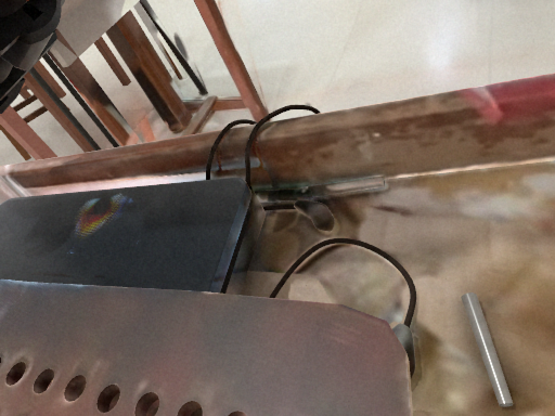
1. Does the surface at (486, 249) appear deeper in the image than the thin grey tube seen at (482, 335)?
Yes.
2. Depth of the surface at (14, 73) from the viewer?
It's about 21.0 cm away.
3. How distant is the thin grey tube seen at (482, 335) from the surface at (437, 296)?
I get 2.4 cm.
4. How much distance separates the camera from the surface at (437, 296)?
16.7 cm from the camera.
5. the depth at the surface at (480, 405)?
It's 13.7 cm away.
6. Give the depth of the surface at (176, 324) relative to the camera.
Maybe 12.2 cm.
